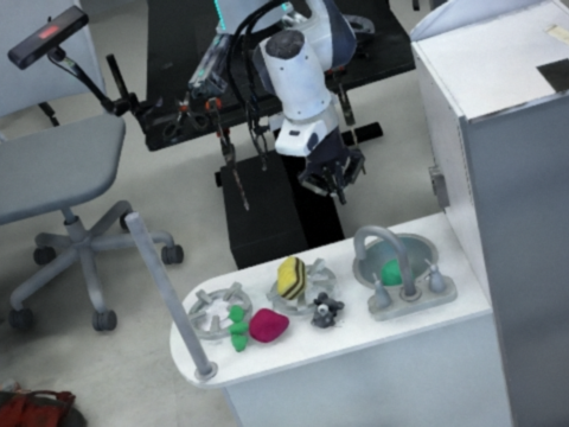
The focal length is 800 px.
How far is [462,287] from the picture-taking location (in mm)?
1437

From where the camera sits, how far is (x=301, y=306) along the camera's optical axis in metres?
1.473

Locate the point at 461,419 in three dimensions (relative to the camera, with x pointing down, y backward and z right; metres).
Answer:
(0.392, -1.537, 0.338)

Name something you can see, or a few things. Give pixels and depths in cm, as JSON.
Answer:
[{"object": "faucet handle", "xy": [435, 285], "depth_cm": 141.2}, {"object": "grey faucet spout", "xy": [395, 239], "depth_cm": 136.1}, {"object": "small grey plush toy", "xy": [331, 305], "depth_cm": 145.3}]

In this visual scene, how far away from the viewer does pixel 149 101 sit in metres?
1.797

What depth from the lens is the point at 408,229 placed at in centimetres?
161.3

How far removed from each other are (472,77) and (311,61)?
0.259 meters

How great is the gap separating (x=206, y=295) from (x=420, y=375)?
0.435m

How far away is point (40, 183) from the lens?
86.72 inches

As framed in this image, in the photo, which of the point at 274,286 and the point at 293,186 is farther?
the point at 293,186

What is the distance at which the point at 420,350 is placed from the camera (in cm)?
142.6

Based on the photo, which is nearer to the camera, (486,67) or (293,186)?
(486,67)

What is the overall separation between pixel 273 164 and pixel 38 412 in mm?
1045

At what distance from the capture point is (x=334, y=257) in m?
1.603

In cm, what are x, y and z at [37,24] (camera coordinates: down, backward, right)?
(-56.0, -236.7, -73.2)

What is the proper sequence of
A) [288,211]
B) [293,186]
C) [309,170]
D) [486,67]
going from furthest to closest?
[288,211], [293,186], [309,170], [486,67]

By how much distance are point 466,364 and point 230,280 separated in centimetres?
49.4

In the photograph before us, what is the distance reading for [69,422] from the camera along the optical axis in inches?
78.04
